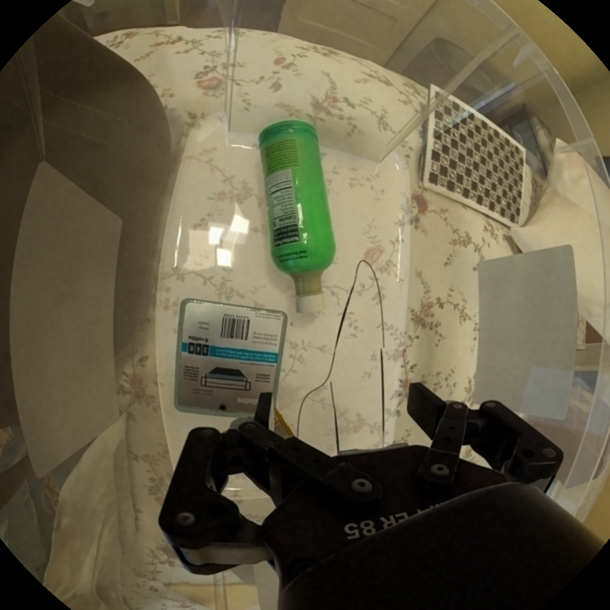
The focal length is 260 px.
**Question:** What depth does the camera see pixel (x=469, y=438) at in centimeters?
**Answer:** 10.3

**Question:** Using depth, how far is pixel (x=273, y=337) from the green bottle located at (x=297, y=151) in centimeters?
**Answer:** 18.2

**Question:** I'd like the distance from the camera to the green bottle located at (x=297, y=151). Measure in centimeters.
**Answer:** 22.6

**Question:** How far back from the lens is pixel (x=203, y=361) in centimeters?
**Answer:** 23.2

